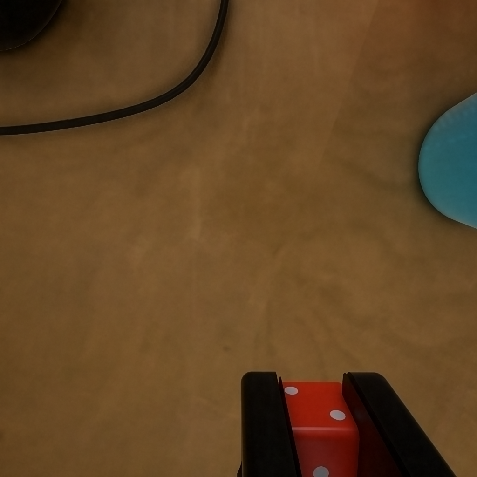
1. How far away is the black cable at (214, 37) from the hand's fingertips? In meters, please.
0.143 metres, roughly.
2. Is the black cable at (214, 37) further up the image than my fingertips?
Yes.
